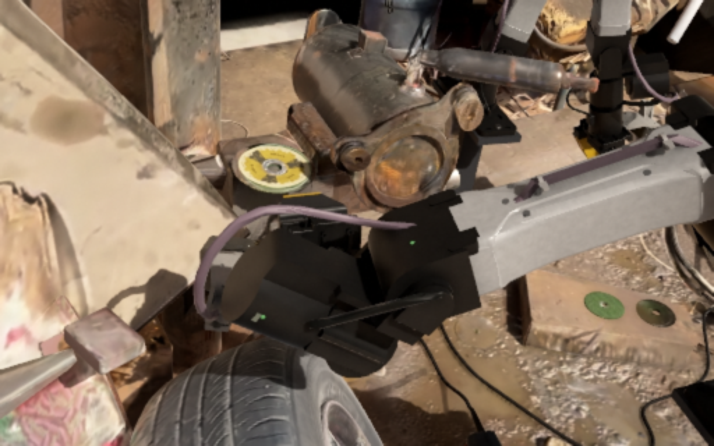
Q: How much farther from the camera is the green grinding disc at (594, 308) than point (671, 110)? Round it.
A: 87 cm
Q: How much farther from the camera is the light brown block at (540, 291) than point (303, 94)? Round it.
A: 56 cm
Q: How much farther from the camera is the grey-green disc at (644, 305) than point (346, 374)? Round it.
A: 89 cm
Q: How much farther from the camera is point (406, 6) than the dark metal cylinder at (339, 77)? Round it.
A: 162 cm
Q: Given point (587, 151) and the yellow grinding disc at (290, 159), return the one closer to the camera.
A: the yellow grinding disc at (290, 159)
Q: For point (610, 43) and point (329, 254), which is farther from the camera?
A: point (610, 43)
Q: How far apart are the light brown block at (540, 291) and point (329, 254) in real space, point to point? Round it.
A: 99 cm
